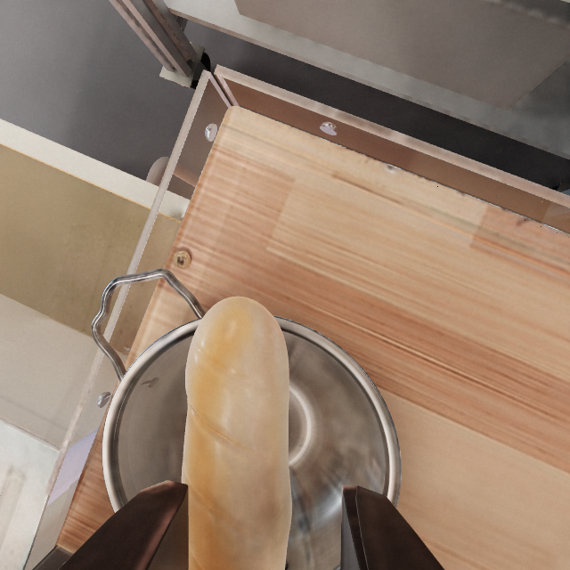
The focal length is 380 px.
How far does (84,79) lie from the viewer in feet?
2.301

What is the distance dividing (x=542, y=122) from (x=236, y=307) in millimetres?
497

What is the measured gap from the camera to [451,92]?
1.479ft

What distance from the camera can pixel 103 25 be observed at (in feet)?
2.270

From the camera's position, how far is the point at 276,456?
102 millimetres

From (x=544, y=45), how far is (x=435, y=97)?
136mm

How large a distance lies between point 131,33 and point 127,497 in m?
0.794

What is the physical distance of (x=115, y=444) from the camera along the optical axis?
0.421 ft

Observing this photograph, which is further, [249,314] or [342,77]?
[342,77]

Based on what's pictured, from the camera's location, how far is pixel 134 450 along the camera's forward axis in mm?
137

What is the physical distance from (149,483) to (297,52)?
1.606ft

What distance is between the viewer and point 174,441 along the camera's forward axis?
149 millimetres

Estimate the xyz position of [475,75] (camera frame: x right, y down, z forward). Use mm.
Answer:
(199, -220, 402)

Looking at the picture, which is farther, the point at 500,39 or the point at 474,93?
the point at 474,93

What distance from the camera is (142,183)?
23.5 centimetres

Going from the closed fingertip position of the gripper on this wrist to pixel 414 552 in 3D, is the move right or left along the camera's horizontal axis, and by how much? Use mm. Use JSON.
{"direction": "right", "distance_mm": 28}

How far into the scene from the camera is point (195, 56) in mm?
588

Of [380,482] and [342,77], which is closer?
[380,482]

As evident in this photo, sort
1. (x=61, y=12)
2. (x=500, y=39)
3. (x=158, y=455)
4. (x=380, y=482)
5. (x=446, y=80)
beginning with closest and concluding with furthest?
1. (x=380, y=482)
2. (x=158, y=455)
3. (x=500, y=39)
4. (x=446, y=80)
5. (x=61, y=12)

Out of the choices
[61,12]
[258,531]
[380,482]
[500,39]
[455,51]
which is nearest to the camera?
[258,531]

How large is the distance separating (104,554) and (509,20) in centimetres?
42.1

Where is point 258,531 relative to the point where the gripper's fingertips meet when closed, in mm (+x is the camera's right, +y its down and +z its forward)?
(-1, 8, 12)

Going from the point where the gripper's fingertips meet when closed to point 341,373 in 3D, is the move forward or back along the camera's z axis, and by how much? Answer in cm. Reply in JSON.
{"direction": "forward", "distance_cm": 4.4}

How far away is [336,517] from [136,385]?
0.084m

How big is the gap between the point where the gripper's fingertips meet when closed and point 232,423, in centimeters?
2.4

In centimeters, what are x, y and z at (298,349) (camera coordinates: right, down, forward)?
(0.5, 2.3, 13.9)

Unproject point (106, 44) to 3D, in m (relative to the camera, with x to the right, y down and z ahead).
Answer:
(-0.322, -0.435, 0.693)
